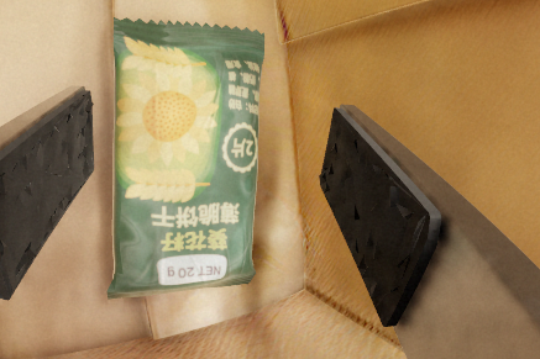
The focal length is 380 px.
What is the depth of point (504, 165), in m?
0.07
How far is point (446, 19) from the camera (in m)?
0.08
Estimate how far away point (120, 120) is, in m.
0.10
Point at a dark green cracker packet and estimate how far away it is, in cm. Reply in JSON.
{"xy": [178, 115], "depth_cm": 11.1}
